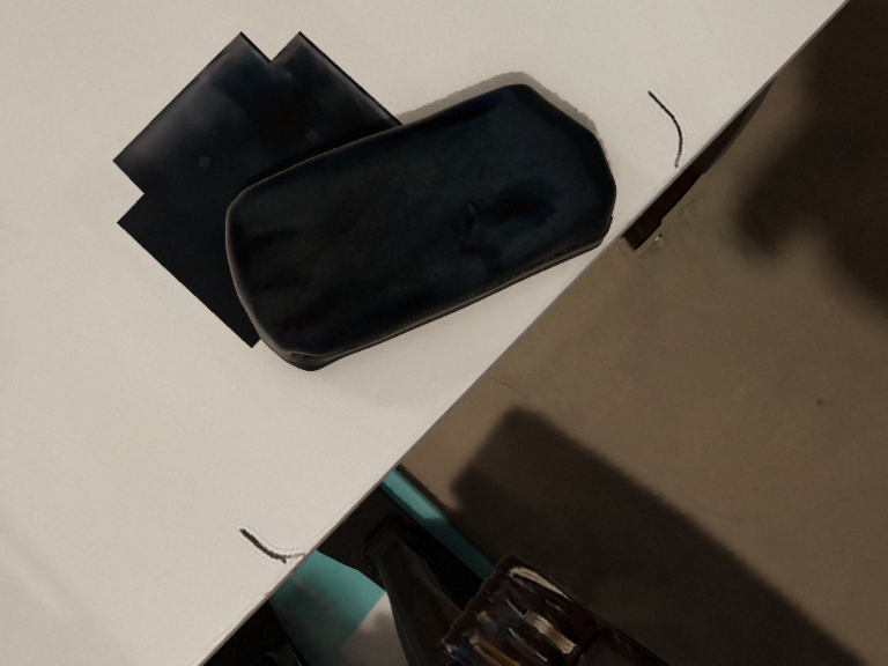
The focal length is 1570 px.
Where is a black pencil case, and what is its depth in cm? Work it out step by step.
Position in the image: (361, 231)
Edges: (238, 296), (599, 143)
Apparent span = sqrt((599 - 238)**2 + (296 - 143)**2) = 392 px
Physical span ~ 20.1 cm
Depth = focal length * physical span / apparent span = 1570 * 20.1 / 392 = 80.5 cm
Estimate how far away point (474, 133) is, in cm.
80.2
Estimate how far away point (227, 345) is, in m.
0.843
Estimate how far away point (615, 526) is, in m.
1.580
